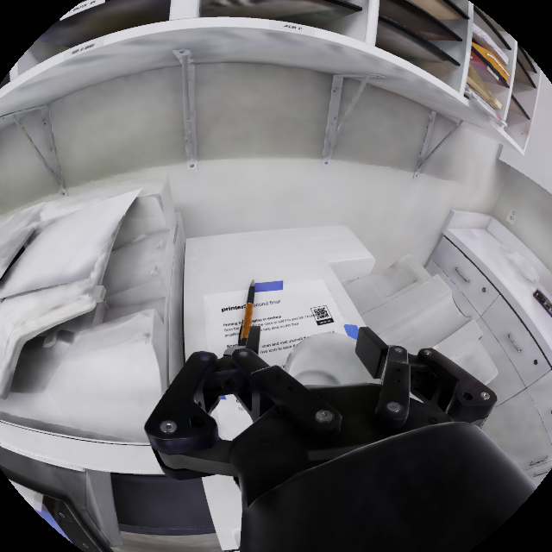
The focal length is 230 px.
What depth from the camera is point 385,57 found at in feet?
0.677

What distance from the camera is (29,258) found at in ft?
0.708

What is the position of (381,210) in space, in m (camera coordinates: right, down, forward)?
(0.416, -0.260, 0.822)

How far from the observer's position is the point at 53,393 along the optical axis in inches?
6.79

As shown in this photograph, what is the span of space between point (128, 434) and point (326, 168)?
75.6 centimetres

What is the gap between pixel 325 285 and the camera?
403 mm

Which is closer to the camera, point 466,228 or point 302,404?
point 302,404

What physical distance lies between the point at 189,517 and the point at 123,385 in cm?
28.2

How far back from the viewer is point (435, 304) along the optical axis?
0.401 metres

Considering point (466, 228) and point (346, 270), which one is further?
point (466, 228)

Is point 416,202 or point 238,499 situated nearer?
point 238,499

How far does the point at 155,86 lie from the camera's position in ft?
1.208

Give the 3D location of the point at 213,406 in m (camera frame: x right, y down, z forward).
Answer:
(-0.031, 0.064, 0.099)

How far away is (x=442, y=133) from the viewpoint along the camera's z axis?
62.1 cm

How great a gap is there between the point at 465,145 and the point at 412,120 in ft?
1.280

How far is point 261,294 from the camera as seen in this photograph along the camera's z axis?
375mm

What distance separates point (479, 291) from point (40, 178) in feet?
5.791
